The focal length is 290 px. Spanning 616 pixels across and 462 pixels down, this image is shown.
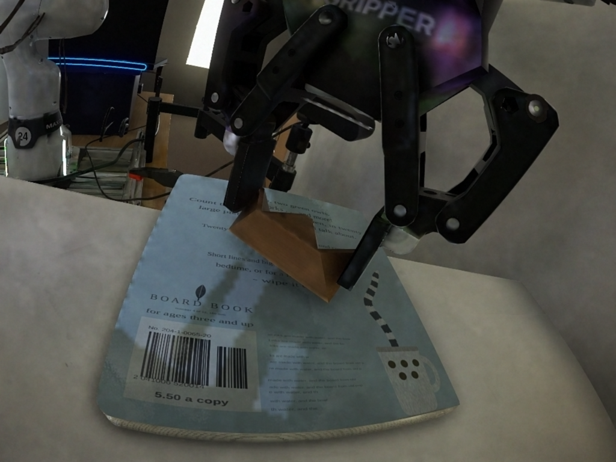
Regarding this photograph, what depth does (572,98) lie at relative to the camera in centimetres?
24.2

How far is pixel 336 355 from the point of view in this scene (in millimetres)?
118

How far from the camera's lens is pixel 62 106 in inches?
15.63

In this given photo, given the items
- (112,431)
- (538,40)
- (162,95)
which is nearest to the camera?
(112,431)

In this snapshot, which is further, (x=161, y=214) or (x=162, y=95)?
(x=162, y=95)

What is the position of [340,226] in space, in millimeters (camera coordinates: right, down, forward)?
(25, -3, 217)

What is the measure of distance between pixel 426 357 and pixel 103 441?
15.4 cm

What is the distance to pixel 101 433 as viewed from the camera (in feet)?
0.215

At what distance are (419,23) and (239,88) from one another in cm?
8.5

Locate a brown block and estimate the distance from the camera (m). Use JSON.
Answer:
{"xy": [281, 234], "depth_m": 0.127}

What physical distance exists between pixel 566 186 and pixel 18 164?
2.868ft

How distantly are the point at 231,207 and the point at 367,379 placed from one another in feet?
0.335

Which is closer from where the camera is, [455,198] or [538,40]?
[455,198]

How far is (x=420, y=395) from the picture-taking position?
11.1 cm

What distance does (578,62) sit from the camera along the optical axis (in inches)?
8.77

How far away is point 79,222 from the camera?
5.56 inches

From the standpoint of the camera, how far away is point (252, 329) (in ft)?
0.379

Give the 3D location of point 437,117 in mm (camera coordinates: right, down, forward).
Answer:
(280, -246, 541)
